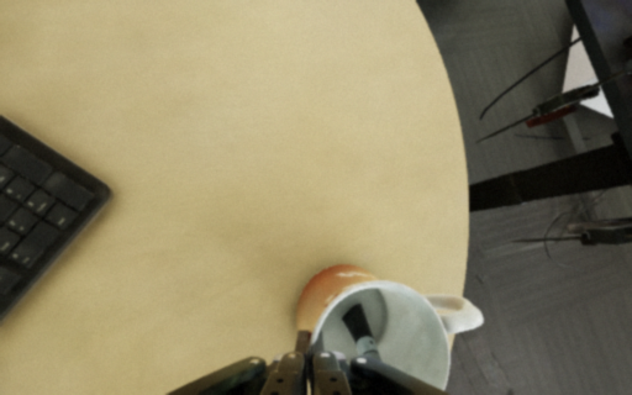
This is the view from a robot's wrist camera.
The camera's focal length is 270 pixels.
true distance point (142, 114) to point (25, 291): 18.1 cm
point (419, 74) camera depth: 32.6 cm
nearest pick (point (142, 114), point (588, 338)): point (142, 114)
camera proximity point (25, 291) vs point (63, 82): point (25, 291)
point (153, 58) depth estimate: 28.1 cm
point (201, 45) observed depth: 29.1 cm
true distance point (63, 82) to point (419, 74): 38.5 cm
